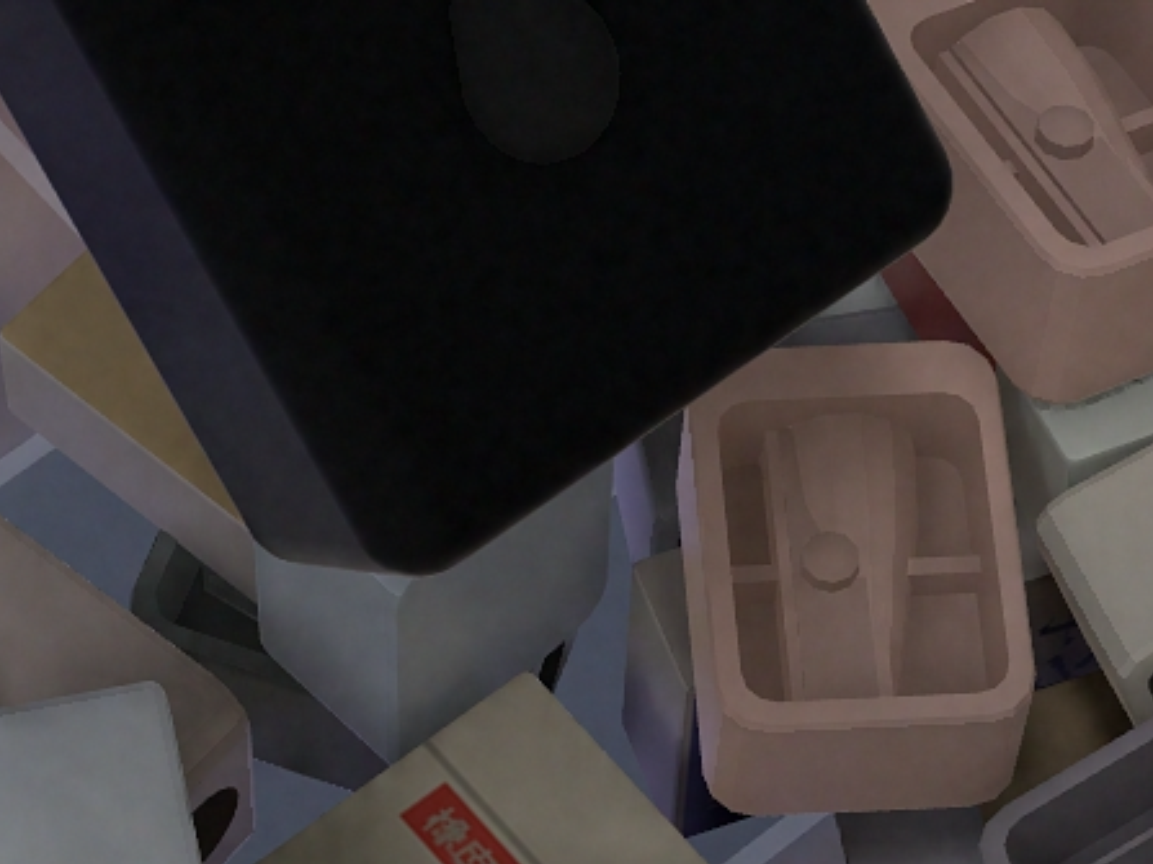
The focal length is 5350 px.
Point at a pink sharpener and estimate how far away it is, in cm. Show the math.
Pixel: (909, 501)
Endpoints: (834, 346), (877, 809)
Size in the image = √((877 − 834)² + (809 − 346)²) = 465 px
Real size ≈ 3.0 cm
Distance = focal length × real size / size in the image = 5350 × 3.0 / 465 = 34.5 cm
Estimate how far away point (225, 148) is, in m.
0.282
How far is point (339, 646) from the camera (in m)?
0.351
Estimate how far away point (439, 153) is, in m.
0.287
